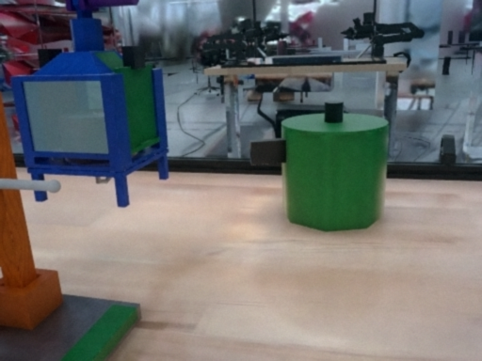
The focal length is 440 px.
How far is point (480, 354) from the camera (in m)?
0.26
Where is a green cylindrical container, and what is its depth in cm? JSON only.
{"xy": [350, 197], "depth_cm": 42.3}
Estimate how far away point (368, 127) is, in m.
0.41
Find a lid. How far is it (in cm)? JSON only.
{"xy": [335, 119], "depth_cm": 44.1}
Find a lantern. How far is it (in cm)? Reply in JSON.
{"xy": [52, 116], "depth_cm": 33.0}
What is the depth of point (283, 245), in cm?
40.8
